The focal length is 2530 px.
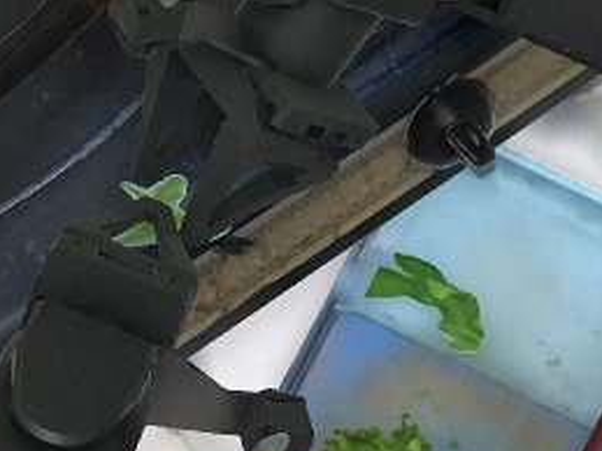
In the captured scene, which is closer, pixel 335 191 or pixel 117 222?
pixel 117 222

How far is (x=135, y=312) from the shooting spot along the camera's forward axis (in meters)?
1.107

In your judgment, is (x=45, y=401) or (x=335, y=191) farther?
(x=335, y=191)

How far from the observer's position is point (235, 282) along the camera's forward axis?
1.365 metres

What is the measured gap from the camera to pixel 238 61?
1.152m

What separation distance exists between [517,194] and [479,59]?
10.9 cm

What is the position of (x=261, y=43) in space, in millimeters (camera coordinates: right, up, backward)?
(-18, 83, -1153)

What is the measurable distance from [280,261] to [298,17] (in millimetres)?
256

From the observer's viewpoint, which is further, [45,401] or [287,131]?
[287,131]

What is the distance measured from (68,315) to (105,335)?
0.019 m

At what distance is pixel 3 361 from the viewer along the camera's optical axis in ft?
3.546

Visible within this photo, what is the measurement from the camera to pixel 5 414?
1038 millimetres

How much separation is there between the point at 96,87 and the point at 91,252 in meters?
0.255

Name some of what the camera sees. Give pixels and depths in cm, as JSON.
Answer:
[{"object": "green leaf sprig", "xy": [421, 275], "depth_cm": 142.5}]

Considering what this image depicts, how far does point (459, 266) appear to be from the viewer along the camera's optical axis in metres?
1.430

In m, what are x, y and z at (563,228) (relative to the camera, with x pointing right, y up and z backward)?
(0.148, -0.002, -1.434)

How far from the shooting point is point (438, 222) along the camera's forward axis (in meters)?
1.436

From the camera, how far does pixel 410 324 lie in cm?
142.2
